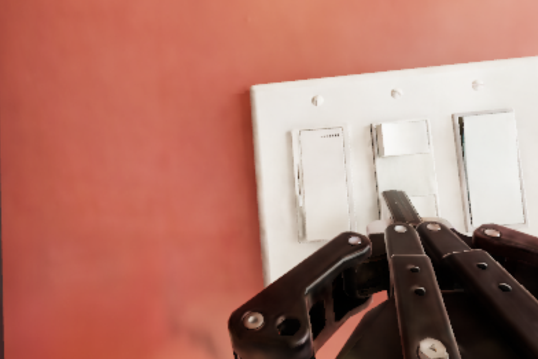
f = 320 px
Range to the rocker switch at (490, 134)?
A. 18 centimetres
B. 11 centimetres
-> A
After going 5.9 centimetres forward, am I still short of the switch plate at (419, 96)?
A. No
B. Yes
-> A
How far is the switch at (411, 142) from the end effector fingertips?
A. 4 centimetres
B. 1 centimetre
C. 2 centimetres
D. 8 centimetres
-> A
Robot: what's my move to the point at (239, 255) in my own frame, on all axes?
A. 8 centimetres to the left / 4 centimetres down / 1 centimetre forward
B. 8 centimetres to the right / 4 centimetres up / 1 centimetre forward
C. 8 centimetres to the left / 4 centimetres up / 1 centimetre forward
D. 8 centimetres to the right / 4 centimetres down / 1 centimetre forward
-> A
How far is the switch plate at (419, 96) laterally from where the fingertips are? A rough figure will do.
-> 2 centimetres to the right
What's the planar correction from the current tool axis to the rocker switch at (490, 134)?
A. 5 centimetres to the left / 3 centimetres up
B. 5 centimetres to the right / 3 centimetres up
C. 5 centimetres to the right / 3 centimetres down
D. 5 centimetres to the left / 3 centimetres down
-> B
